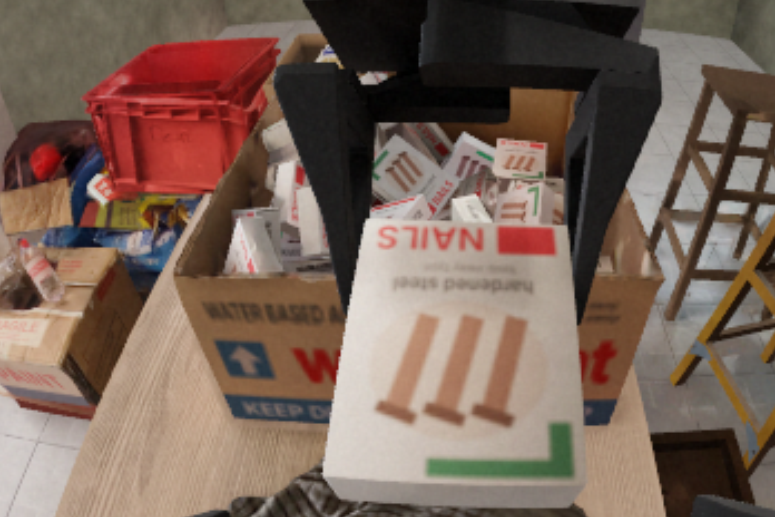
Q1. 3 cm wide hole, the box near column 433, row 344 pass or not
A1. No

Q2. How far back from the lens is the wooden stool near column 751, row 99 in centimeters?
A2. The scene depth at the wooden stool near column 751, row 99 is 134.6 cm.

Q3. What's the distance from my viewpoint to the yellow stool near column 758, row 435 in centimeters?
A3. The yellow stool near column 758, row 435 appears at a camera distance of 119.4 cm.

